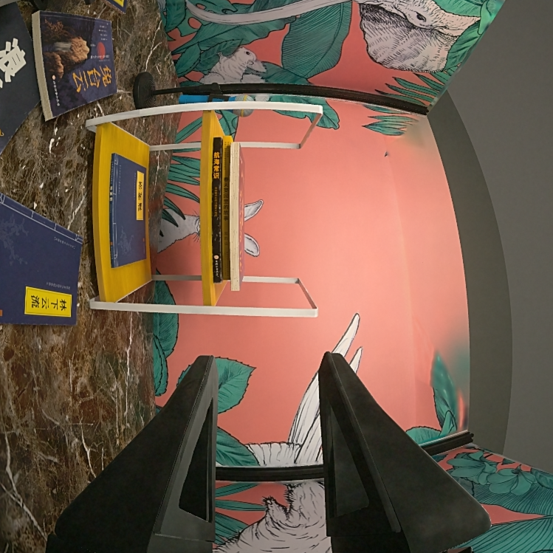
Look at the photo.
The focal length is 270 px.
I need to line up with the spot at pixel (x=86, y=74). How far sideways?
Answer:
25.2 cm left.
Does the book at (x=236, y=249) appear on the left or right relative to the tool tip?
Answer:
Left.
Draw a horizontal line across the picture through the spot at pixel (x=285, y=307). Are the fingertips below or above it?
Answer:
Below.
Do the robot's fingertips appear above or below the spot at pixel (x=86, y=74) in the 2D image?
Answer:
Below.
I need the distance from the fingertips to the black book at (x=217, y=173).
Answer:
About 31.8 cm.
